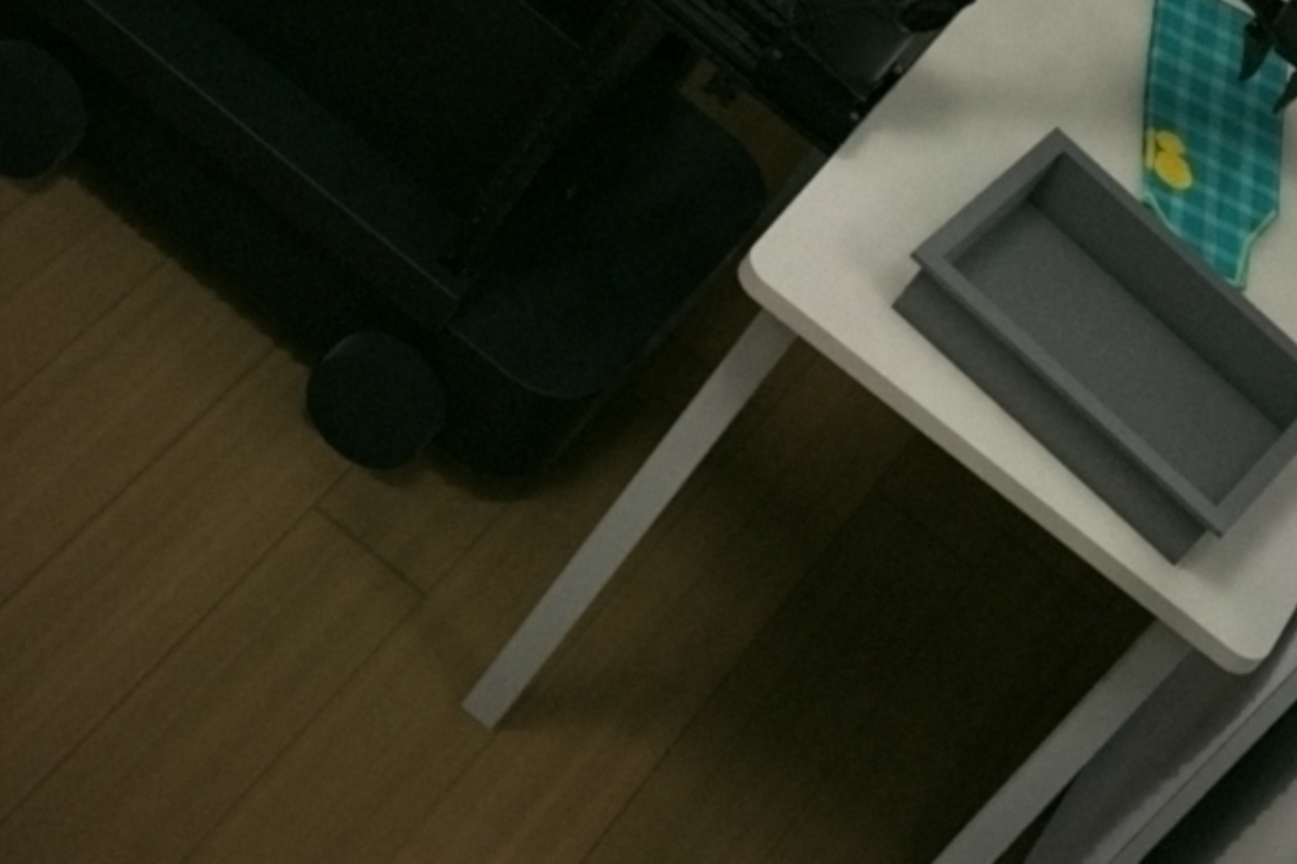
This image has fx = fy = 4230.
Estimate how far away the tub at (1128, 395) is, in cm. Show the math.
True span ≈ 38.1 cm
Opposite edges: (962, 207), (1268, 484)
Apparent span = sqrt((1268 - 962)^2 + (484 - 207)^2) = 413 px
Distance = focal length * true span / apparent span = 4230 * 38.1 / 413 = 390.2 cm
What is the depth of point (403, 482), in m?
4.502
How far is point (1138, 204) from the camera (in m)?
4.071
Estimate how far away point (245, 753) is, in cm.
415.5
